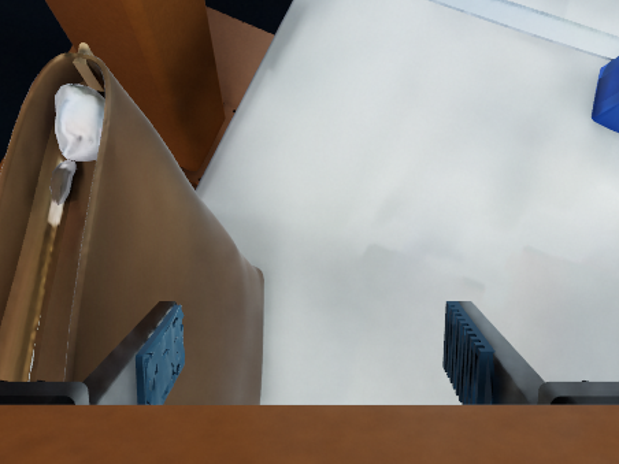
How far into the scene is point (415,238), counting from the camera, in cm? 54 cm.
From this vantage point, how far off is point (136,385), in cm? 15 cm.
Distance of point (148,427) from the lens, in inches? 4 in.
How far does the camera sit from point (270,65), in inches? 23 in.
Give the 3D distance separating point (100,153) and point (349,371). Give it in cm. 35 cm.
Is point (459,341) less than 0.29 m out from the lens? Yes.
